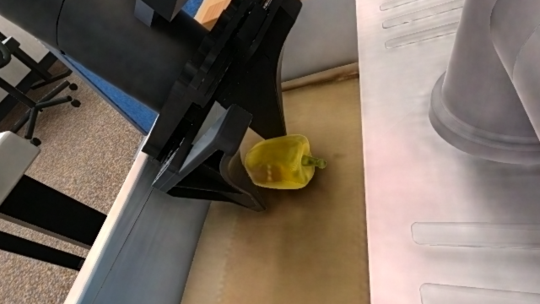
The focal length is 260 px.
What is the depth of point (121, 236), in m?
0.17
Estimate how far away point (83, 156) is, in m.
1.39
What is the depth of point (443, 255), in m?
0.07
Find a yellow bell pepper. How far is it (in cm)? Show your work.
Pixel: (289, 163)
Edge pixels: (280, 136), (290, 189)
Size in pixels = √((290 − 280)² + (189 − 136)²) = 54 px
Real size ≈ 4.3 cm
Depth = focal length × real size ÷ size in pixels = 260 × 4.3 ÷ 54 = 20.7 cm
